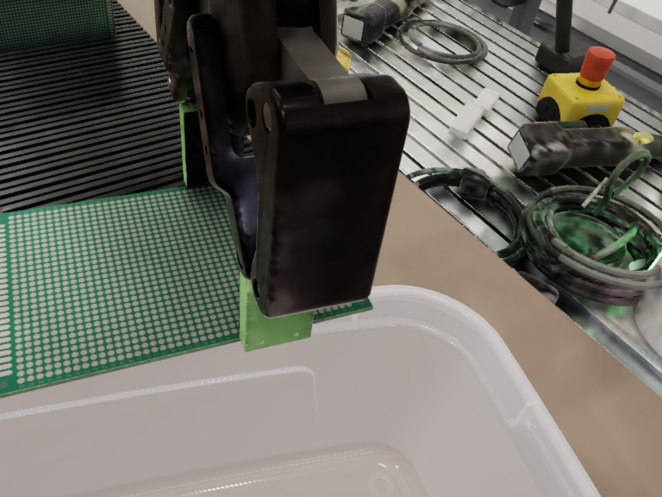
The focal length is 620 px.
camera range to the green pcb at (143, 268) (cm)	21.6
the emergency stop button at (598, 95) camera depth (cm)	79.4
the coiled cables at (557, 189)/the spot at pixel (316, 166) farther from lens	coiled cables at (557, 189)
